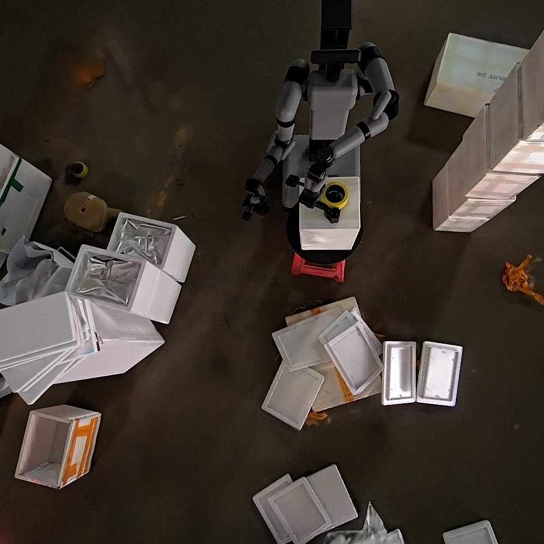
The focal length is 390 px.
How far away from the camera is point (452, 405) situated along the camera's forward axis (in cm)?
220.8

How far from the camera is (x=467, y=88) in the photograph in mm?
2370

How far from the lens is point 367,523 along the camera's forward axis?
6.987 feet

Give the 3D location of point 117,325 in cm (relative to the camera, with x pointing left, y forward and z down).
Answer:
(76.6, 191.6, 26.6)

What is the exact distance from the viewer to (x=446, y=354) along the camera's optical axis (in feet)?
7.456

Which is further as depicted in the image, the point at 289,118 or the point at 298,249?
the point at 298,249

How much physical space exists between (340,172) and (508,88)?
0.958m

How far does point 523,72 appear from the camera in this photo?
4.891 ft

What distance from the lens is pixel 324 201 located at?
1557 millimetres

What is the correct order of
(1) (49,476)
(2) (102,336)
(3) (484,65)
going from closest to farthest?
(2) (102,336)
(1) (49,476)
(3) (484,65)

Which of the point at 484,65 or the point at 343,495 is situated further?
the point at 484,65

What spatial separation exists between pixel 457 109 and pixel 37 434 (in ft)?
10.567

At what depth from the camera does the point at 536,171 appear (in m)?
1.653

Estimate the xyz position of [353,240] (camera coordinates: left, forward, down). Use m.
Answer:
(-0.367, 1.741, -0.142)

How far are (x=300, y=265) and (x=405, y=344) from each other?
0.773 meters

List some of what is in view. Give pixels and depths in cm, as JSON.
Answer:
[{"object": "lid", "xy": [447, 362], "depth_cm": 226.3}, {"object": "crumpled plastic bag", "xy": [15, 290], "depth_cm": 215.2}]

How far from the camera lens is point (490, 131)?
5.666ft

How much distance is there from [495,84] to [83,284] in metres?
2.630
